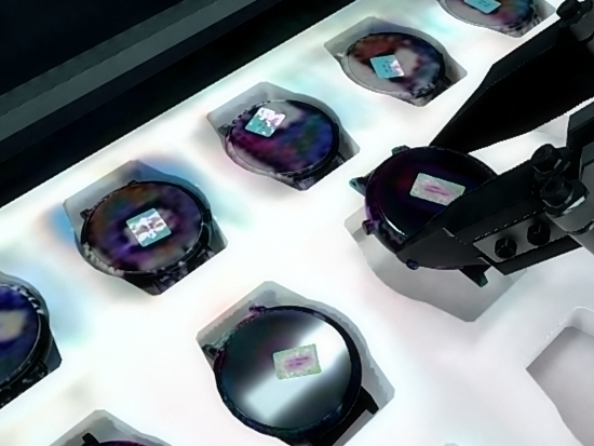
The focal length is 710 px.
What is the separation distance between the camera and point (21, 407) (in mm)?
210

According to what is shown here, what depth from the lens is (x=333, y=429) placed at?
8.28 inches

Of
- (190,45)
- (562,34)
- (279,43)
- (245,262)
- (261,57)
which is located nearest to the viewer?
(562,34)

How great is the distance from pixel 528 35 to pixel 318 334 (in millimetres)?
178

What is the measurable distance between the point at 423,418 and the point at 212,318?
0.072 meters

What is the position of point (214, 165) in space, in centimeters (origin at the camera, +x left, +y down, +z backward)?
(3.1, -2.2, -26.9)

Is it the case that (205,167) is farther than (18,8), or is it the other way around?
(18,8)

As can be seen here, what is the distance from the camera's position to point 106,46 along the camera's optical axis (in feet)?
3.450

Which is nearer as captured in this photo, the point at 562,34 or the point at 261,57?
the point at 562,34

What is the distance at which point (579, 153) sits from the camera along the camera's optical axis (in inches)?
5.92

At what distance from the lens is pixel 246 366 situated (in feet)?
0.719

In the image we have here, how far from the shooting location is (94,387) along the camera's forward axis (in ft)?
0.700

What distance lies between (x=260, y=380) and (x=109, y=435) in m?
0.049

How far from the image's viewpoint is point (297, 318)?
0.753ft

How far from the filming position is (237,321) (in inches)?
9.45

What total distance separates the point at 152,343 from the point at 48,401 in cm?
3.4

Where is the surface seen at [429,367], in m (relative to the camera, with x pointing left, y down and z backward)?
(-0.040, 0.044, -0.217)
